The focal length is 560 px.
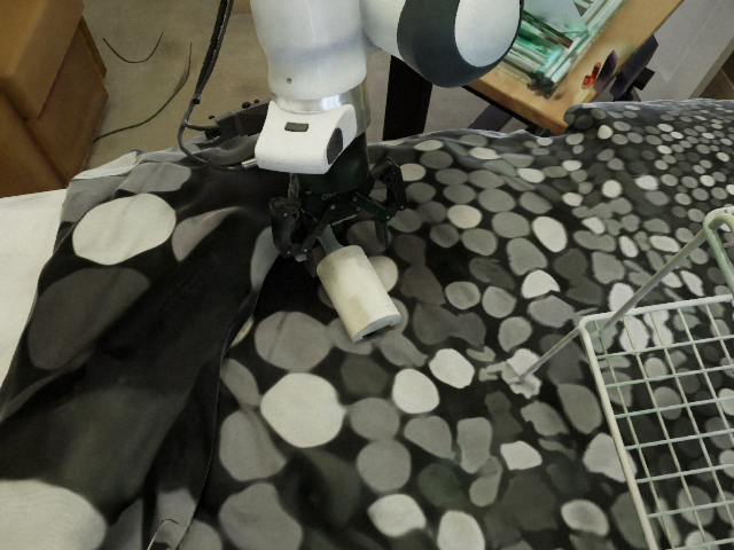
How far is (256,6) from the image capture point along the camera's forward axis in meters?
0.430

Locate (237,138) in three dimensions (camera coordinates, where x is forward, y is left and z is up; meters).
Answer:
(0.850, 0.197, 0.209)

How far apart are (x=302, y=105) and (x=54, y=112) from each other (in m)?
1.303

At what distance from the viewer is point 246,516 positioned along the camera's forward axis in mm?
542

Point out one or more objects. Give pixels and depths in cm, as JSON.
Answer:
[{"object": "white wire shelf rack", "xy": [716, 219], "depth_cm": 31.3}, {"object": "cream cylinder", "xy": [352, 285], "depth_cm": 62.7}]

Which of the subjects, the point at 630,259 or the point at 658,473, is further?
the point at 630,259

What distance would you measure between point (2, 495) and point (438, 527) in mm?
391

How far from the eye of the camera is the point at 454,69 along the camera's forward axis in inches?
16.44

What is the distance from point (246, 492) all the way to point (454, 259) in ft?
1.169

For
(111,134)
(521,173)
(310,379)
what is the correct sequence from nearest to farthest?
(310,379)
(521,173)
(111,134)

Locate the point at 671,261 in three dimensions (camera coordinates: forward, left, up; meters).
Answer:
(0.360, -0.197, 0.009)

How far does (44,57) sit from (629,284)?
1.448m

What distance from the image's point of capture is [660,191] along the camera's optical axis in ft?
2.455

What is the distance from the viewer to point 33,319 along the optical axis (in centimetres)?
57.2

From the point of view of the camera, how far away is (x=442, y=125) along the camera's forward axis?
187.0cm

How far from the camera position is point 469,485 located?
0.582 metres

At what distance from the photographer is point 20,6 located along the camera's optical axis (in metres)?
1.370

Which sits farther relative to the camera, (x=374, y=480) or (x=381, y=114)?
(x=381, y=114)
